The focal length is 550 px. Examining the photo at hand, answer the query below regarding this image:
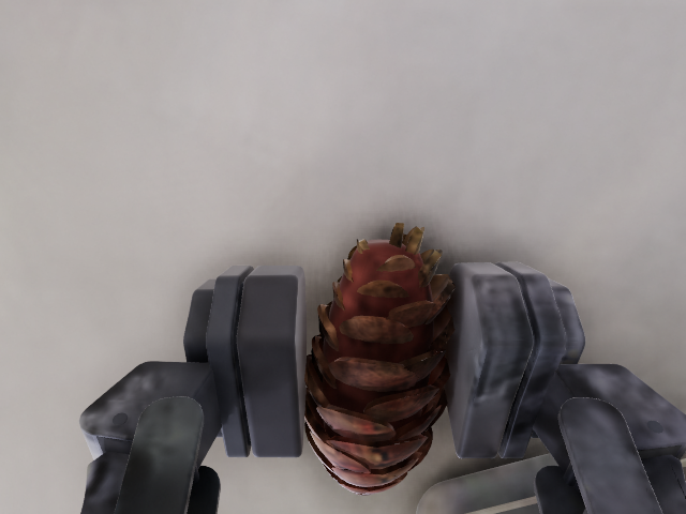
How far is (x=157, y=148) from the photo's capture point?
126 mm

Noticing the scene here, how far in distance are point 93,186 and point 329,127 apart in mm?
57

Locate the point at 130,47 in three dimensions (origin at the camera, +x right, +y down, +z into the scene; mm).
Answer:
(-46, -46, 119)

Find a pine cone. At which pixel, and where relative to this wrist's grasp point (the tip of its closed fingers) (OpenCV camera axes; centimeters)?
(377, 353), offset (0.0, 1.2, -1.5)

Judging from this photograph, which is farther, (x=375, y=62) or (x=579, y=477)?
(x=375, y=62)

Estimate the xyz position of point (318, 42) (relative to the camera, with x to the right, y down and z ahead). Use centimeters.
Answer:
(-0.5, -4.7, 12.0)

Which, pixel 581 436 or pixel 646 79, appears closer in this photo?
pixel 581 436

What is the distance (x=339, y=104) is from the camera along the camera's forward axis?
124 millimetres

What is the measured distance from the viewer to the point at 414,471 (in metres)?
0.154

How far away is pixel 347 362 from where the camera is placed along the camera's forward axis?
0.110 metres

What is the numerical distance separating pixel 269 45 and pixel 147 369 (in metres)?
0.073

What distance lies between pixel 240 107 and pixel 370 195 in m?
0.036

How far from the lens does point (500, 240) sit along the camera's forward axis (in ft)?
0.441

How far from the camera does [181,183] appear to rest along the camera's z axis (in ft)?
0.420

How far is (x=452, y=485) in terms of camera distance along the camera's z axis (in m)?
0.148

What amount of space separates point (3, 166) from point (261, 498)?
0.109 metres

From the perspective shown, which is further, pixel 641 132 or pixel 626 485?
pixel 641 132

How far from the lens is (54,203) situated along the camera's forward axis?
0.129 m
